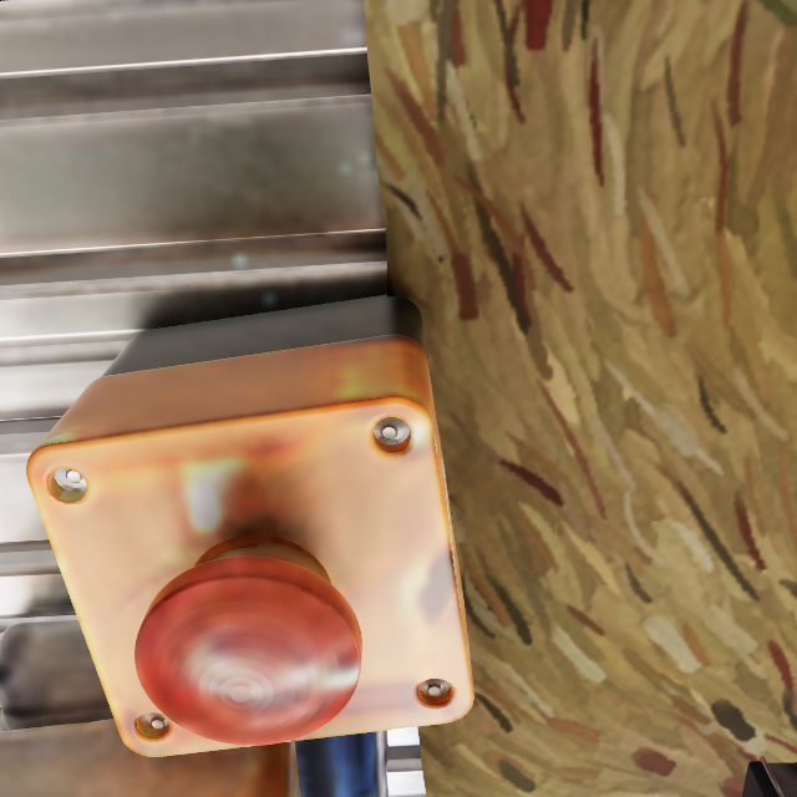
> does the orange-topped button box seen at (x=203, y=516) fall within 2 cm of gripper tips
No.
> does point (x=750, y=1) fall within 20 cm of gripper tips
Yes.
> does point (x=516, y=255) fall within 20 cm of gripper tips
Yes.
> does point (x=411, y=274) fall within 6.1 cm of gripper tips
No.
